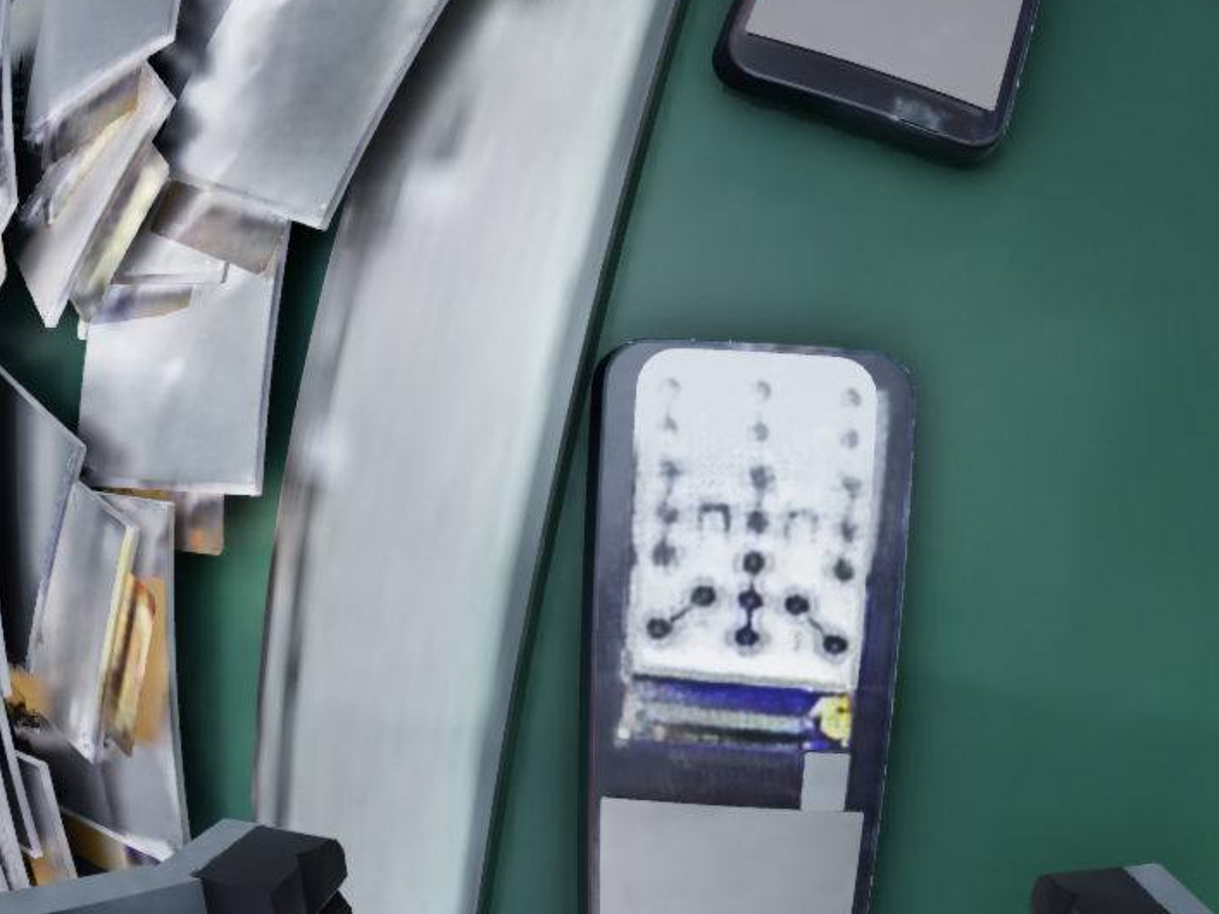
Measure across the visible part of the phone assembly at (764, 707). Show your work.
Physical span: about 5.0 cm
Edge pixels: (579, 697), (891, 714)
Apparent span = sqrt((891 - 579)^2 + (714 - 697)^2) = 312 px
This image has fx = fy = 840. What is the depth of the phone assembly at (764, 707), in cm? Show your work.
Depth = focal length * physical span / apparent span = 840 * 5.0 / 312 = 13.5 cm
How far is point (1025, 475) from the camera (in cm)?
13.4
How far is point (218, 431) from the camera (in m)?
0.121
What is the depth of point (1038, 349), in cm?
13.2
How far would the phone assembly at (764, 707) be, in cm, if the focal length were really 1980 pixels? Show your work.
Depth = focal length * physical span / apparent span = 1980 * 5.0 / 312 = 31.7 cm
